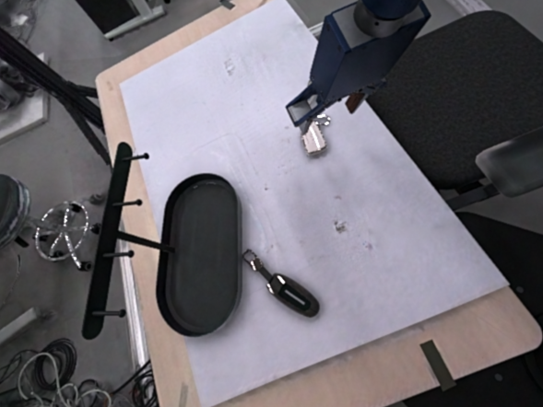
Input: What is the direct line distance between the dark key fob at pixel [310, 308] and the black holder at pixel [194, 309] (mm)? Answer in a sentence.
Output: The dark key fob at pixel [310, 308] and the black holder at pixel [194, 309] sit about 205 mm from each other.
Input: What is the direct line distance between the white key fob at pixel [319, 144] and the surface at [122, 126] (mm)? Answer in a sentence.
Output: The white key fob at pixel [319, 144] and the surface at [122, 126] sit about 530 mm from each other.
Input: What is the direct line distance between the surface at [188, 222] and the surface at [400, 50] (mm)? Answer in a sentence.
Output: The surface at [188, 222] and the surface at [400, 50] sit about 419 mm from each other.
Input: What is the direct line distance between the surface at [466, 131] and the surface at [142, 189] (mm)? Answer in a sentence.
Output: The surface at [466, 131] and the surface at [142, 189] sit about 831 mm from each other.
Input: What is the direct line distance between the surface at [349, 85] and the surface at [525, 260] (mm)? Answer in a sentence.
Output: The surface at [349, 85] and the surface at [525, 260] sit about 642 mm from each other.
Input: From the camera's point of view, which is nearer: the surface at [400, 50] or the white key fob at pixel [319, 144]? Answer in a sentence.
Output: From the camera's viewpoint, the closer of the surface at [400, 50] and the white key fob at pixel [319, 144] is the surface at [400, 50].
